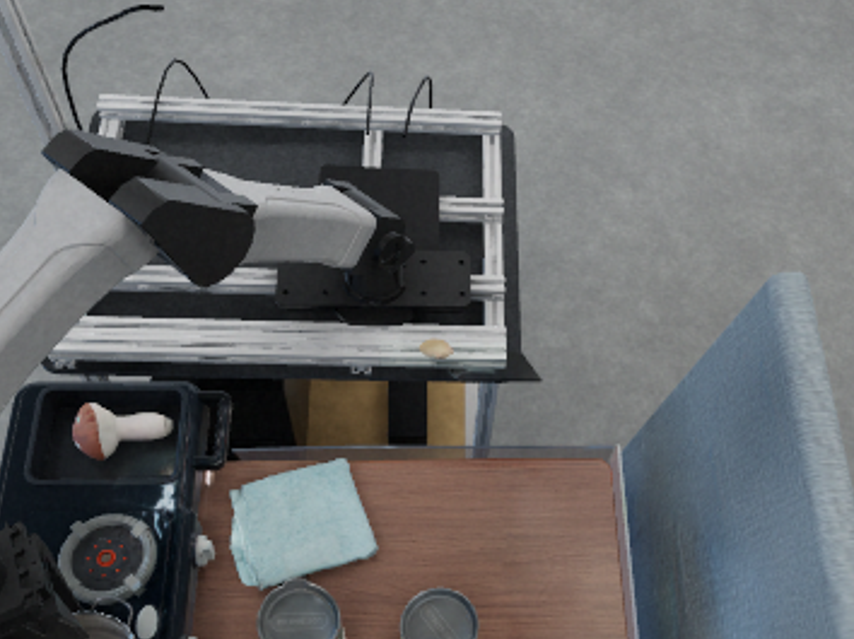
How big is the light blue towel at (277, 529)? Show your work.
Real size ≈ 12.2 cm
Edges: (232, 543), (361, 504)
Size in pixels = √((361 − 232)² + (543 − 504)²) = 135 px
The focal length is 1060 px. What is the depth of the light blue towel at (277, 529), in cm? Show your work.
Distance = focal length × real size ÷ size in pixels = 1060 × 12.2 ÷ 135 = 95.8 cm
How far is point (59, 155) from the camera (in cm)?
67.0
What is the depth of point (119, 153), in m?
0.695
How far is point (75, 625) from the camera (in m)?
0.820
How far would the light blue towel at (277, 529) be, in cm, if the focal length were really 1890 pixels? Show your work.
Distance = focal length × real size ÷ size in pixels = 1890 × 12.2 ÷ 135 = 170.8 cm
